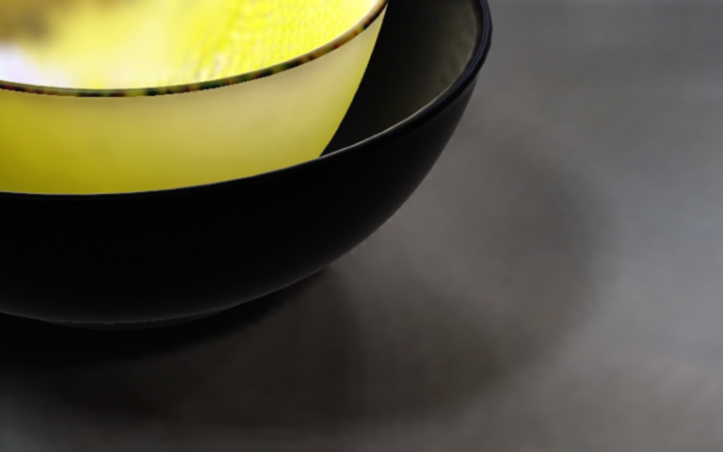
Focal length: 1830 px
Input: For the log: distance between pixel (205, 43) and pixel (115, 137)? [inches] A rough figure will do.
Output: approx 4 inches
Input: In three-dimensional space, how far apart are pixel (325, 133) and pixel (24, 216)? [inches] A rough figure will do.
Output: Around 3 inches, point to point.
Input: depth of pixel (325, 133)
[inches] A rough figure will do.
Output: The camera is 14 inches from pixel (325, 133).
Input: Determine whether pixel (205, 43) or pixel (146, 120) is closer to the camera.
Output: The nearer one is pixel (146, 120).
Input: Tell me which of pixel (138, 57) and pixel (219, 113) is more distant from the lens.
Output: Pixel (138, 57) is the more distant one.
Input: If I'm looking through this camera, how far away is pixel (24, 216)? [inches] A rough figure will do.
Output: 12 inches or so.
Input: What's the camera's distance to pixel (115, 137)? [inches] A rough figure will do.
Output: Somewhere near 13 inches.
